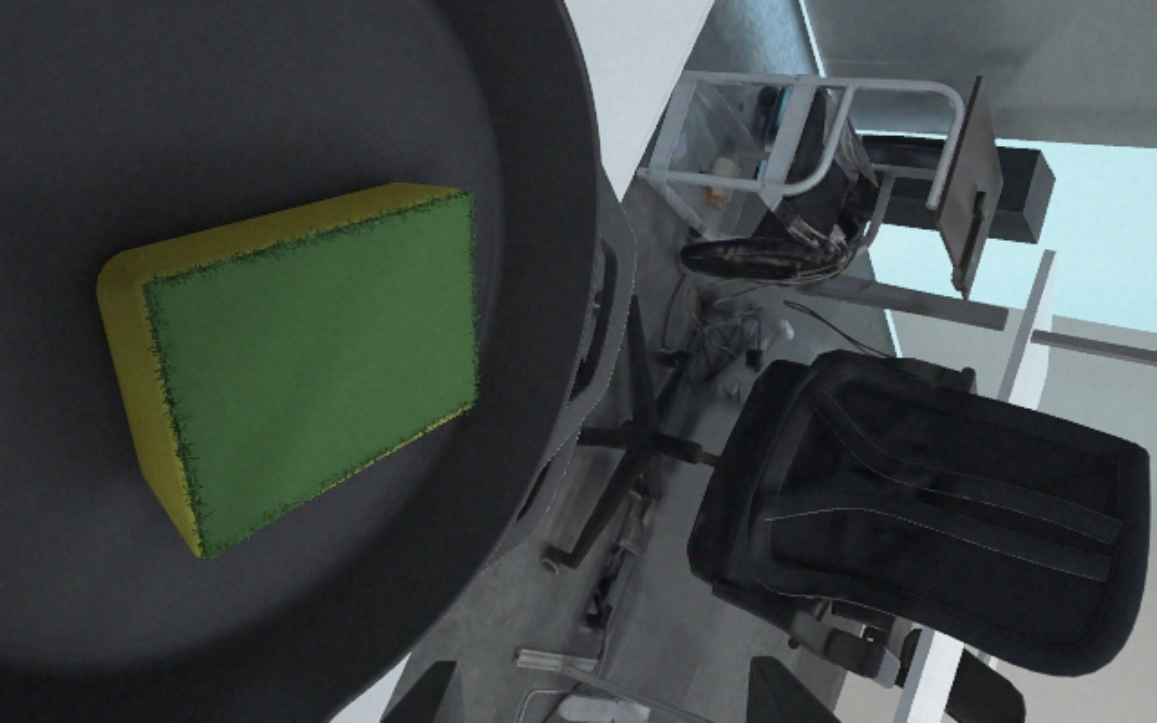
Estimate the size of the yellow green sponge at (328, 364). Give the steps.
True span ≈ 9.3 cm
Endpoints: (126, 416), (478, 327)
Span in the image = √((478 − 126)² + (416 − 327)²) = 363 px
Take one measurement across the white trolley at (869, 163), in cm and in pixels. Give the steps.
True span ≈ 74.4 cm
Endpoints: (665, 117), (999, 193)
Span in the image = √((999 − 665)² + (193 − 117)²) = 343 px
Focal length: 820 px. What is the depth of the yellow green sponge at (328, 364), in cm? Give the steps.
Depth = focal length × true span / span in the image = 820 × 9.3 / 363 = 21.0 cm
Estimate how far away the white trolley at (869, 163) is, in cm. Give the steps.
Depth = focal length × true span / span in the image = 820 × 74.4 / 343 = 177.9 cm
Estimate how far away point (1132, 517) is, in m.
1.19
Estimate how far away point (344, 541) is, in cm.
25.8
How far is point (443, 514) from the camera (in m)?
0.27
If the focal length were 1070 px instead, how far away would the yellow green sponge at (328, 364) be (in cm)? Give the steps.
Depth = focal length × true span / span in the image = 1070 × 9.3 / 363 = 27.4 cm
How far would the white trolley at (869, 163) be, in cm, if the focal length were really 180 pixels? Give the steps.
Depth = focal length × true span / span in the image = 180 × 74.4 / 343 = 39.0 cm
